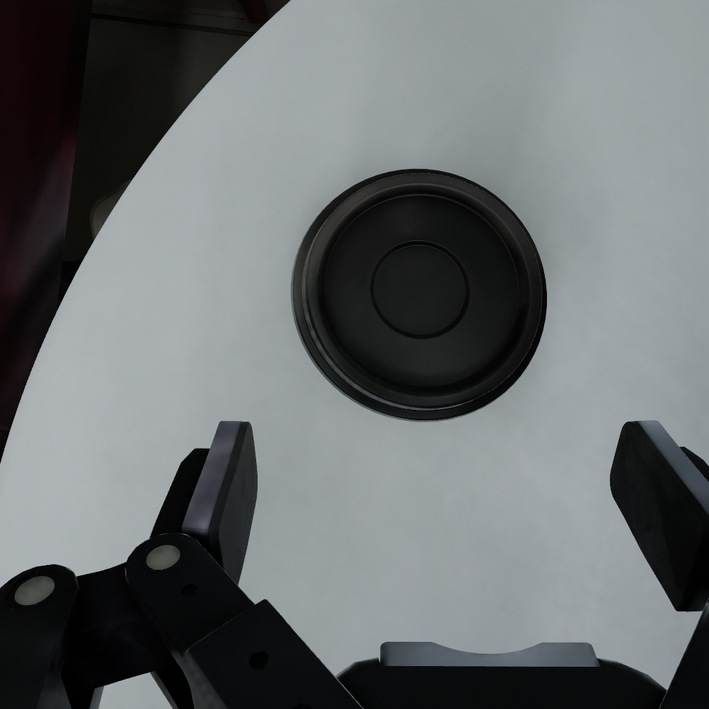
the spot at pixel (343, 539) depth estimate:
29.0 centimeters
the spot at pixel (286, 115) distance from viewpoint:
28.9 centimeters
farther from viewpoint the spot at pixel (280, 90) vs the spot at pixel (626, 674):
The spot at pixel (280, 90)
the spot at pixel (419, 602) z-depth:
28.9 centimeters
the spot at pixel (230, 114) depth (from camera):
28.9 centimeters
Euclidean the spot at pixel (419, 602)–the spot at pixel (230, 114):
24.7 centimeters
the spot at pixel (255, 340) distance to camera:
29.0 centimeters
